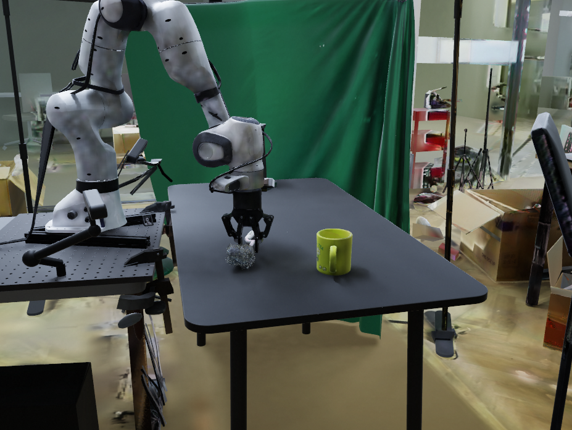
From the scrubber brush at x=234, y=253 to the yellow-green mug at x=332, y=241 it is 0.24 metres.
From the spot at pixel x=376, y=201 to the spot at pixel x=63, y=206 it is 1.27 metres.
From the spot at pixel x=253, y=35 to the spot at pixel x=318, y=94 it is 0.37 metres.
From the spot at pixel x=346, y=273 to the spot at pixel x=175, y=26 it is 0.72 metres.
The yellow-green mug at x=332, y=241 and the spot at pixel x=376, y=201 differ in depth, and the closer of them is the yellow-green mug at x=332, y=241.
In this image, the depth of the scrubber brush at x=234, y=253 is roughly 1.32 metres.
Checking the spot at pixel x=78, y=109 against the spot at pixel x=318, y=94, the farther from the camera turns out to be the spot at pixel x=318, y=94.
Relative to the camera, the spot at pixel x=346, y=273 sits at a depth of 1.32 metres.
